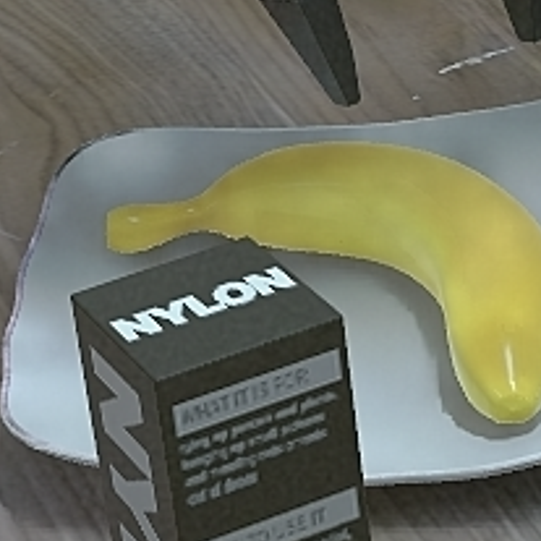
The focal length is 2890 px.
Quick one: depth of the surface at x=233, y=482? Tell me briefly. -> Roughly 0.554 m.
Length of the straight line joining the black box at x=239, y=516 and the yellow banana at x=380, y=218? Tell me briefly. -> Looks like 0.270 m.
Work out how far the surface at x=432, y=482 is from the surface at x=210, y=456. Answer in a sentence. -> That's roughly 0.201 m.
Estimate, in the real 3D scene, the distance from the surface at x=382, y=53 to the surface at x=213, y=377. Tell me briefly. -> Looks like 0.459 m.
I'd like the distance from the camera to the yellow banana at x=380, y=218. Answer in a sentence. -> The depth is 0.817 m.
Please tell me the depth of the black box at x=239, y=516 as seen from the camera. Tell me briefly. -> Estimated at 0.557 m.
